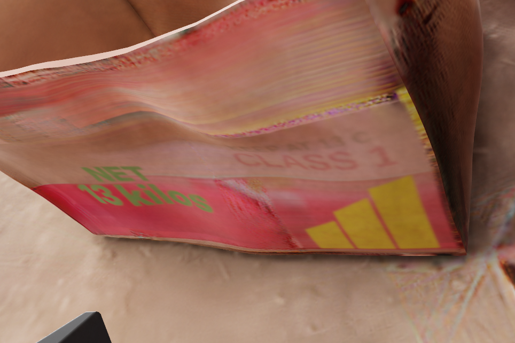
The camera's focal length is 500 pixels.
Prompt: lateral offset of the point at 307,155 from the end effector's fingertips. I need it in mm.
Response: left by 12 mm

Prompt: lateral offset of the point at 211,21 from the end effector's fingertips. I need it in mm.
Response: left by 57 mm

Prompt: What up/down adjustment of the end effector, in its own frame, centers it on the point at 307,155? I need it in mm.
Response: down by 66 mm

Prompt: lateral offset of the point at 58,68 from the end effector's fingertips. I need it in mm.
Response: left by 153 mm

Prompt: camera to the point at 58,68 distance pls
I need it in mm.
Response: 289 mm

